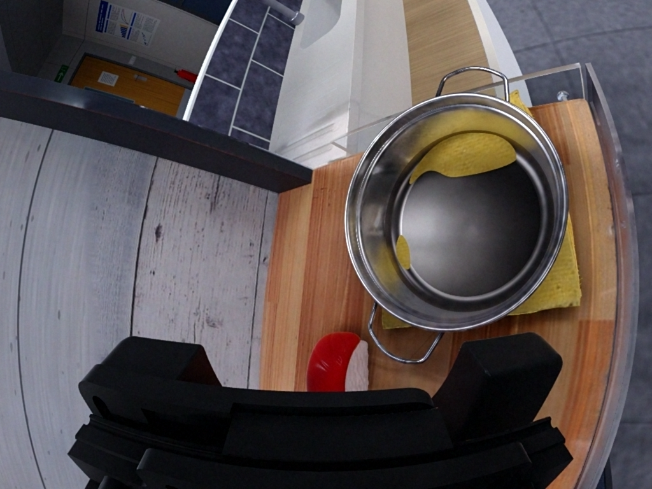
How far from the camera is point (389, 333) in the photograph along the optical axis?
15.7 centimetres

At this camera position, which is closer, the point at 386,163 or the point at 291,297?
the point at 386,163

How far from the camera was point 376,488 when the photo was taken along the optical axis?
0.076 ft

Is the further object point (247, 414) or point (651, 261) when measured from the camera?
point (651, 261)

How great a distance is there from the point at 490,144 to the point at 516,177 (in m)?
0.020

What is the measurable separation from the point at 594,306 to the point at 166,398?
5.58 inches

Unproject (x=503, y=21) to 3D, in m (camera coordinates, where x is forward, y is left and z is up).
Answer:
(0.649, -0.597, 0.749)

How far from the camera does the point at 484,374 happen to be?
0.041 metres

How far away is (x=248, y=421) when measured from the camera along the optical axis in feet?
0.110

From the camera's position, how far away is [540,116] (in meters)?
0.108

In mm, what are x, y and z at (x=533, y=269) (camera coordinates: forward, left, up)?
(97, -84, -10)

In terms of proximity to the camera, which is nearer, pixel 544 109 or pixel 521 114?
pixel 521 114

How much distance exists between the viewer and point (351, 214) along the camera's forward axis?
14.3 centimetres

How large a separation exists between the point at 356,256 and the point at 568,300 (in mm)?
96

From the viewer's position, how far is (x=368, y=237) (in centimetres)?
14.4

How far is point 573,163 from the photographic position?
0.096 metres

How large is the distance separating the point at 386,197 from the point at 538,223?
0.079 metres
